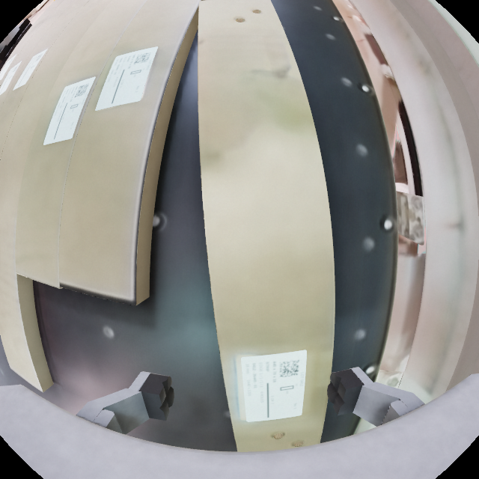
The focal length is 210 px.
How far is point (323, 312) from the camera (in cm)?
11.3
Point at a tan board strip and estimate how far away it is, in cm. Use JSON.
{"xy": [246, 177], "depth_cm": 11.3}
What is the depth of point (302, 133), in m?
0.113
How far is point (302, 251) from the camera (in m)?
0.113
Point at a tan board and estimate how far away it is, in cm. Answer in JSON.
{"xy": [37, 220], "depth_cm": 11.3}
